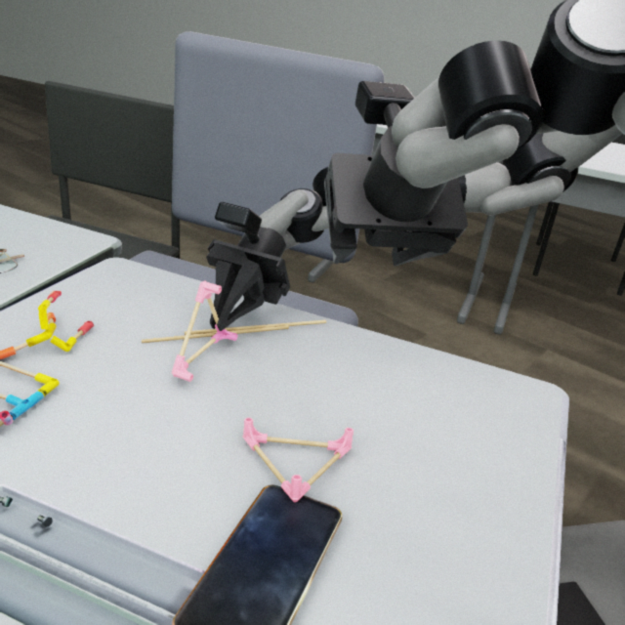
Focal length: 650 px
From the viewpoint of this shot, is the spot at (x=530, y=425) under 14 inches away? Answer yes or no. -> no
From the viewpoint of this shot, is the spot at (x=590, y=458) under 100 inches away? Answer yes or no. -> yes
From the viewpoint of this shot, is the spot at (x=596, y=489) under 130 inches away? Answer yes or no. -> yes
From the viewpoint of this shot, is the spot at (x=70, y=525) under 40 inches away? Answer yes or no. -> yes
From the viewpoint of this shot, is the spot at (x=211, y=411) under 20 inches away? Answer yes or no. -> no
